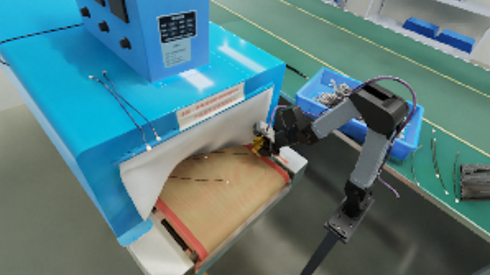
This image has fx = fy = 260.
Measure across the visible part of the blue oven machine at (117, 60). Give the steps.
Real size: about 44.9 cm
Edges: (35, 116), (208, 0)
Apparent size = sqrt((208 - 35)^2 + (116 - 0)^2) = 208 px
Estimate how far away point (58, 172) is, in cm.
143.7
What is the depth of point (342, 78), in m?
1.10
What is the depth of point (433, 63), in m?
1.56
